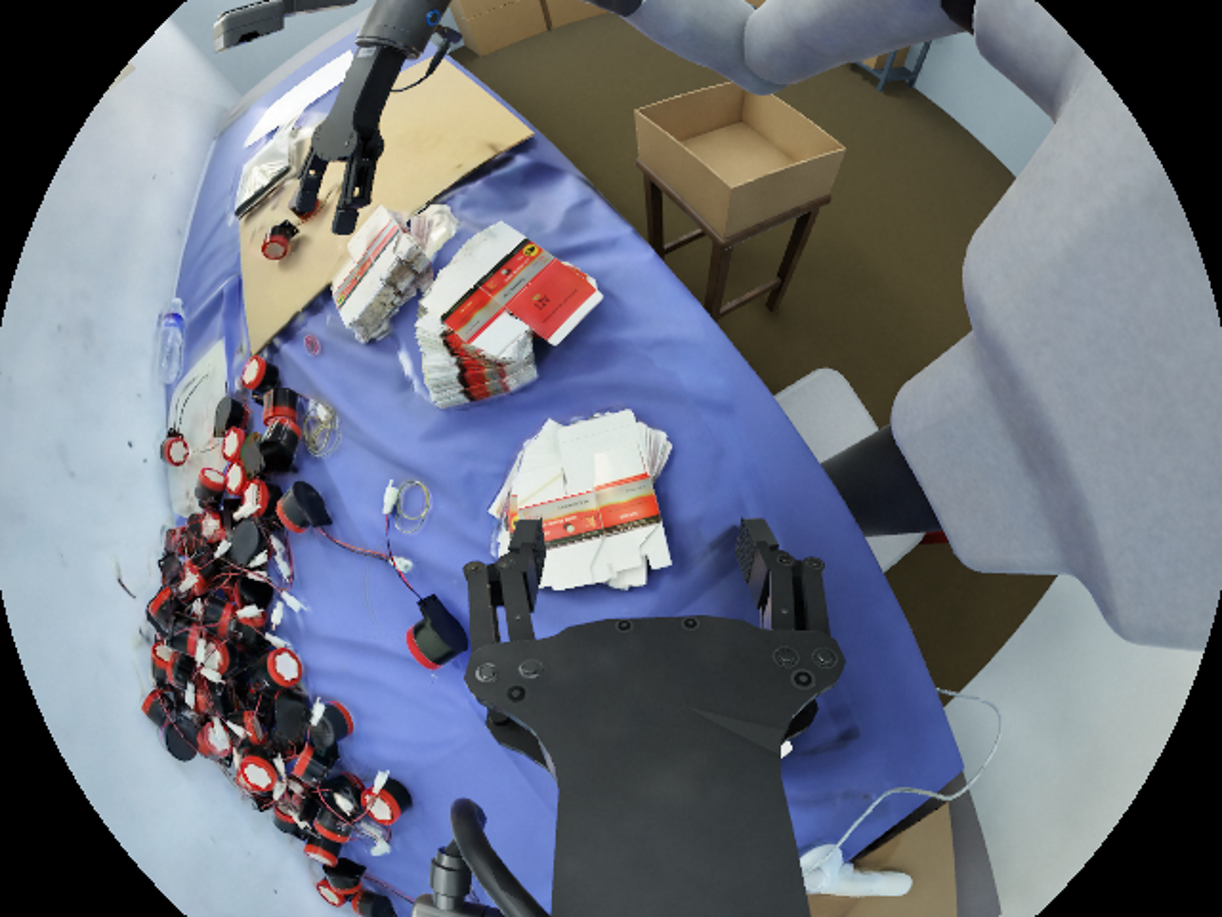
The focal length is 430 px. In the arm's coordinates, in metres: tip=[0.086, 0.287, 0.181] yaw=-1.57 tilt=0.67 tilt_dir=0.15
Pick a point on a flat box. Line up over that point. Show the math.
Flat box: at (577, 533)
Spot straight below the gripper: (654, 539)
Error right in the image: about -0.072 m
Error up in the image: about 0.006 m
Image right, in the arm's axes = (cos(yaw), sin(yaw)) = (cos(-1.57), sin(-1.57)) = (0.001, -1.000)
Image up, in the arm's axes = (-sin(yaw), cos(yaw)) = (1.000, 0.001)
Move = error right * image right + error up * image up = -0.072 * (0.001, -1.000) + 0.006 * (1.000, 0.001) = (0.006, 0.072) m
Target = tip + move = (0.086, 0.287) + (0.006, 0.072) = (0.092, 0.359) m
Length of the move = sqrt(0.006^2 + 0.072^2) = 0.072 m
Lined up to begin with (within 0.02 m)? 0.072 >= 0.02, so no
